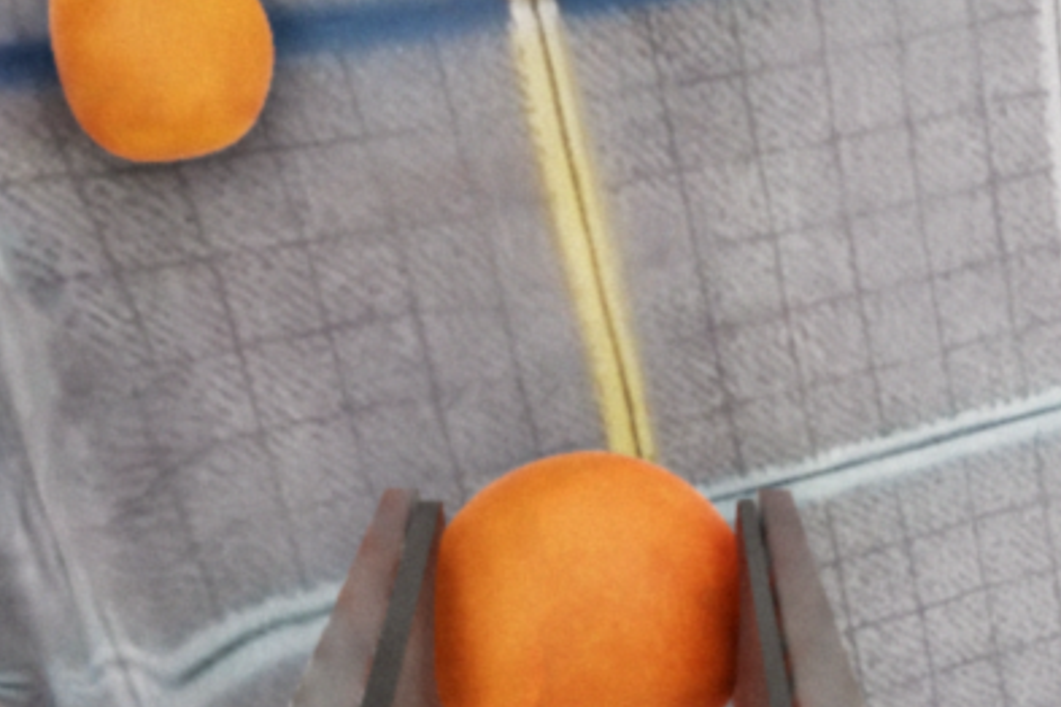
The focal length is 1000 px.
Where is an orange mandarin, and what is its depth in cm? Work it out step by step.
Location: (603, 613)
Edges: (435, 600), (739, 600)
Size in pixels = 739 − 435 = 304 px
Actual size ≈ 3.5 cm
Distance = focal length × actual size ÷ size in pixels = 1000 × 3.5 ÷ 304 = 11.5 cm
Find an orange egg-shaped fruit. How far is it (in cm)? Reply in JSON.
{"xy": [166, 31], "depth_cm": 15.1}
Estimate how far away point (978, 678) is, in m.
0.237
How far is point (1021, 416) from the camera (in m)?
0.228
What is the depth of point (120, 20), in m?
0.148
